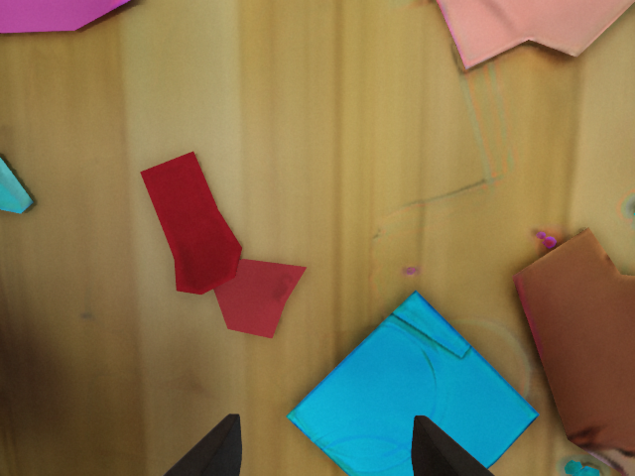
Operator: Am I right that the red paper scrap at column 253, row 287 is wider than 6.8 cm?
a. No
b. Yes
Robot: a
